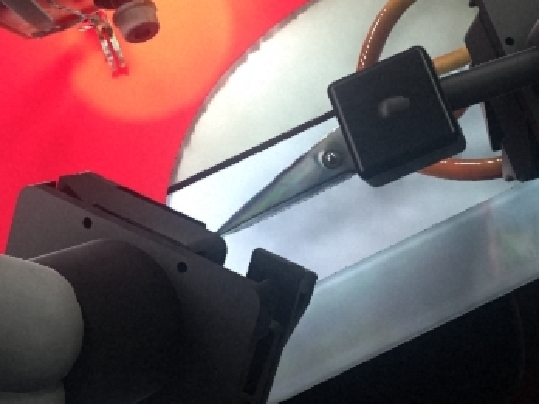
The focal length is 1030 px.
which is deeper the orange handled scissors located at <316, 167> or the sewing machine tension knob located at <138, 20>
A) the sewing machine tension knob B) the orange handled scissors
B) the orange handled scissors
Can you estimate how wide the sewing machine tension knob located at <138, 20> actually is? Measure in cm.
1.7 centimetres
